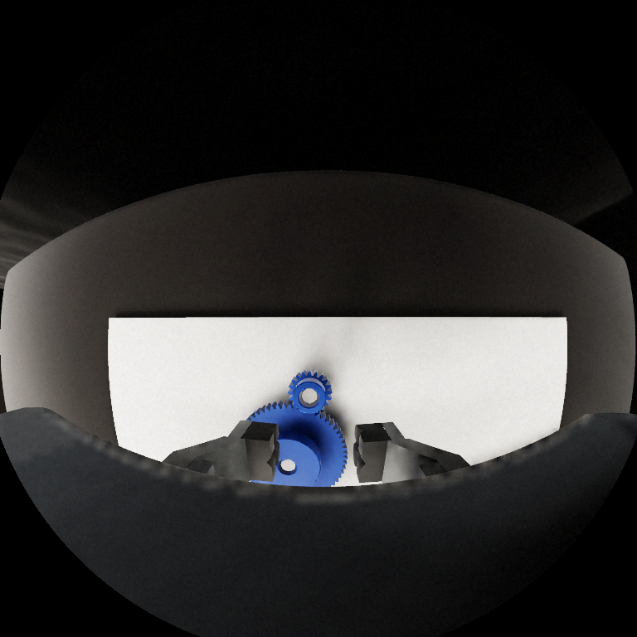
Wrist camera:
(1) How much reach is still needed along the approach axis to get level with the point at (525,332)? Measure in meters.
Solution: 0.04 m
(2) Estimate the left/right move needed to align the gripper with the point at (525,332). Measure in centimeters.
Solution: right by 15 cm
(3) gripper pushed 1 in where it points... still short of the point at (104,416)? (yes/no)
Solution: yes
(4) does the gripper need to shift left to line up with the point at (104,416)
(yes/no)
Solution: yes
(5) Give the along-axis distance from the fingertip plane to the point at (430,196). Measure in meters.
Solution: 0.06 m
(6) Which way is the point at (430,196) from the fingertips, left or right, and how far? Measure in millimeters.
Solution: right by 82 mm
